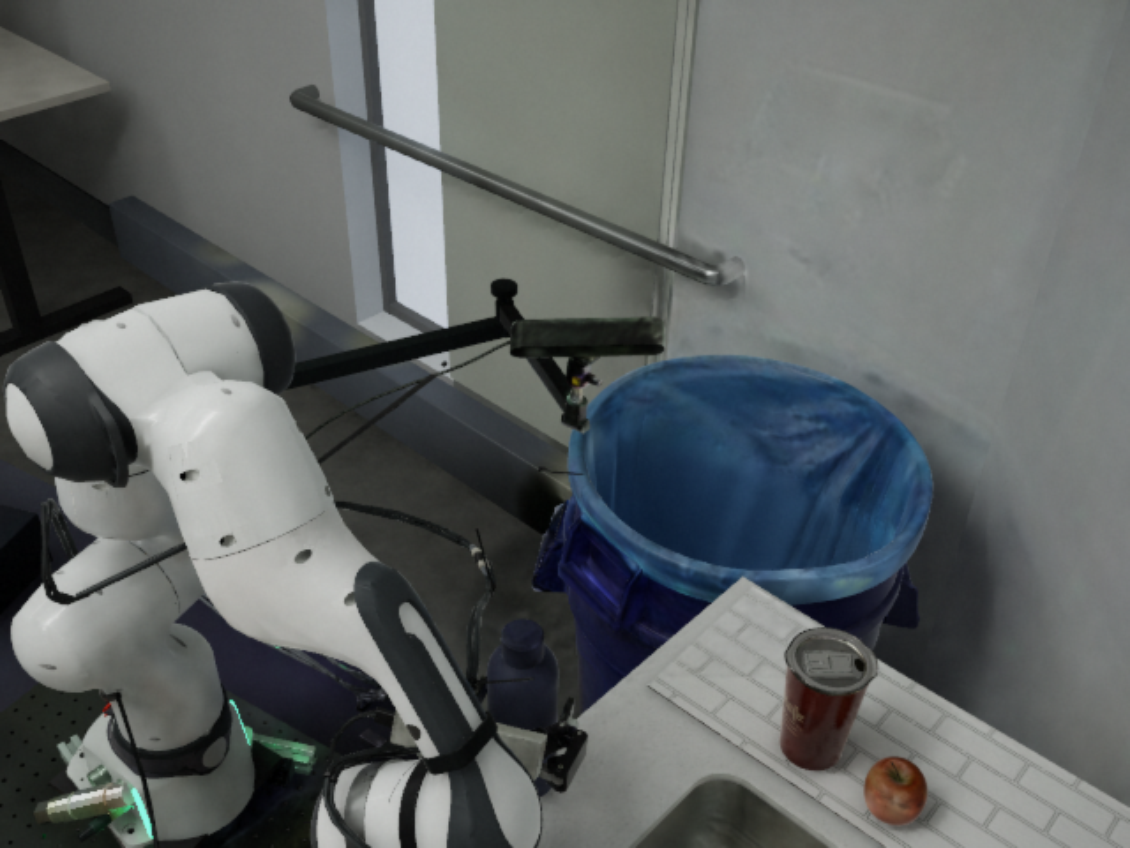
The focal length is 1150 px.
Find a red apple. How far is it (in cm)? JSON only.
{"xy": [897, 783], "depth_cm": 117.5}
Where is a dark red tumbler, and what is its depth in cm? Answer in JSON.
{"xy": [823, 737], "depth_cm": 120.4}
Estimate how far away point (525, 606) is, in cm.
264.5
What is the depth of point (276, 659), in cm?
153.5
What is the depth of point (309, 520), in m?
0.814
